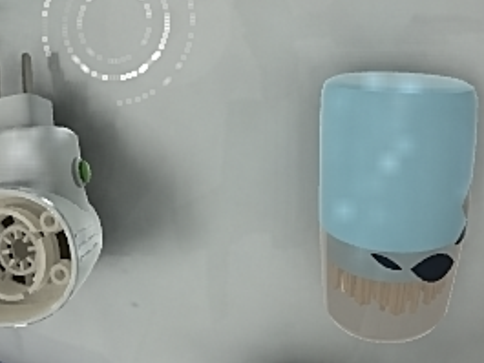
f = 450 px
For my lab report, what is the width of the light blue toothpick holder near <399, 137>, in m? approx. 0.041m
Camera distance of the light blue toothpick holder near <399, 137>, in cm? approx. 10.5cm
